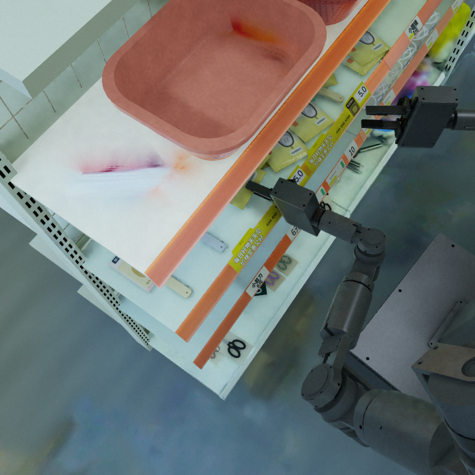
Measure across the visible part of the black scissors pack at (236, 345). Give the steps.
Actual span ≈ 8.3 cm
Edge pixels: (229, 357), (241, 338)
Span in pixels = √((241 − 229)² + (357 − 338)²) = 22 px
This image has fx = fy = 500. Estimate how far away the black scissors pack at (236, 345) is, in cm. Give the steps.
Depth = focal length × actual span ÷ span in pixels = 500 × 8.3 ÷ 22 = 188.6 cm
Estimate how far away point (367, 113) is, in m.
1.094
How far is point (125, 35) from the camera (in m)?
0.903
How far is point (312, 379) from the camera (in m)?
0.870
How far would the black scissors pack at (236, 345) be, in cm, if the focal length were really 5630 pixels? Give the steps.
Depth = focal length × actual span ÷ span in pixels = 5630 × 8.3 ÷ 22 = 2124.0 cm
